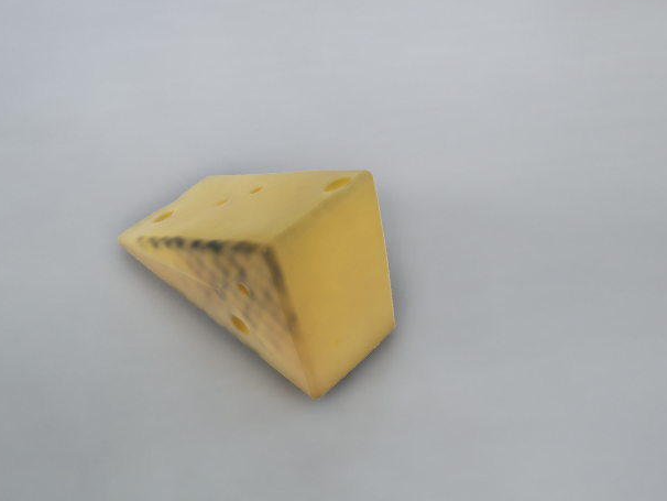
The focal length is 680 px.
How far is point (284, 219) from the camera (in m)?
0.144
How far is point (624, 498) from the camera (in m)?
0.168
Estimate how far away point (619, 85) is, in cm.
25.3
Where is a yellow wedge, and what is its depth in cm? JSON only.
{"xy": [313, 293], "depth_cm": 15.1}
